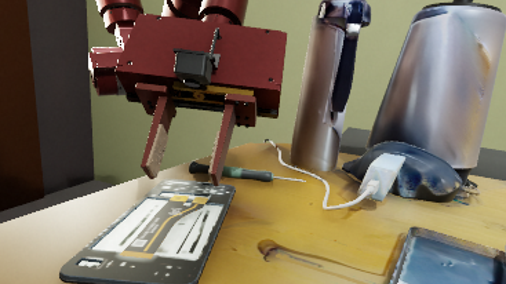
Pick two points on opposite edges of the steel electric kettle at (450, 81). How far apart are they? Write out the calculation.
Actual size ≈ 12.1 cm
Opposite edges: (397, 62), (492, 97)
Size in pixels = √((492 − 397)² + (97 − 62)²) = 101 px
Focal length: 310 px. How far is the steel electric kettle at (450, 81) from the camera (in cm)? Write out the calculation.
Depth = focal length × actual size / size in pixels = 310 × 12.1 / 101 = 37.1 cm
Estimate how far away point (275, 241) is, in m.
0.236
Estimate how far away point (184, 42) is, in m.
0.286
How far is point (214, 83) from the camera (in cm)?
26.9
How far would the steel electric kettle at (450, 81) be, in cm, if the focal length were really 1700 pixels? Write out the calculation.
Depth = focal length × actual size / size in pixels = 1700 × 12.1 / 101 = 203.7 cm
